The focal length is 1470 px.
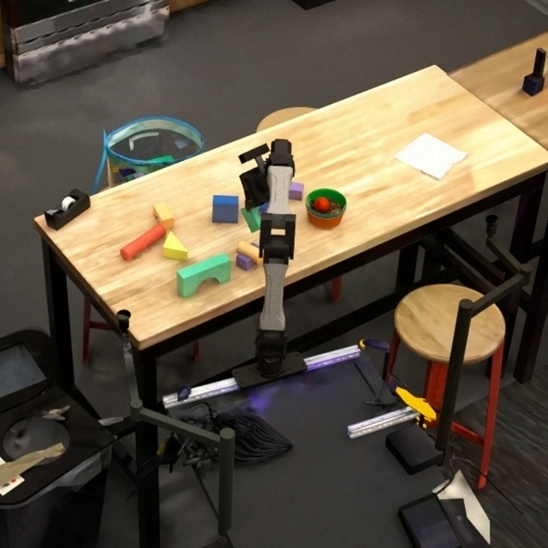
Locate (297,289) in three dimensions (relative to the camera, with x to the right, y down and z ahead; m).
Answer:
(0.068, 0.046, 4.213)

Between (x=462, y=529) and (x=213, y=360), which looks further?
(x=213, y=360)

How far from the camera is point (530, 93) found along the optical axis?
4799mm

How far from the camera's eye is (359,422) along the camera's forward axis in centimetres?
383.2

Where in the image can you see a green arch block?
(221, 262)

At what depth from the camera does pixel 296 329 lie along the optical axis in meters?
5.388

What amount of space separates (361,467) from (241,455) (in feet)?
1.013

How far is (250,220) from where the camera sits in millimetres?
4105

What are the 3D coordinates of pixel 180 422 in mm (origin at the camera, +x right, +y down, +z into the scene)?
(-219, 347, 3425)

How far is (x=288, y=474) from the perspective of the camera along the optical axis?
3726 millimetres

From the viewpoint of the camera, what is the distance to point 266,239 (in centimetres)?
373.0

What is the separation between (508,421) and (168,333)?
1618 mm

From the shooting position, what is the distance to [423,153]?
4556 millimetres

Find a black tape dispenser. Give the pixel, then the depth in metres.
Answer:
(77, 205), 4.243 metres

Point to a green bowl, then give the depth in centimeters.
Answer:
(333,195), 431.3 centimeters

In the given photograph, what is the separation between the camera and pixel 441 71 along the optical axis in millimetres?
4895

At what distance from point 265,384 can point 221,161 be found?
0.850 meters

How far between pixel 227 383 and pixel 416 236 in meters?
0.841

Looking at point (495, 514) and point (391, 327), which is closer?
point (495, 514)

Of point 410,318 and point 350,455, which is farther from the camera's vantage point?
point 410,318

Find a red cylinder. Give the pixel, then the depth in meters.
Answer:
[129,253], 4.118 meters

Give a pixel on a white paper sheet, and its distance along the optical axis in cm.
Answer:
(443,156), 454.9 cm
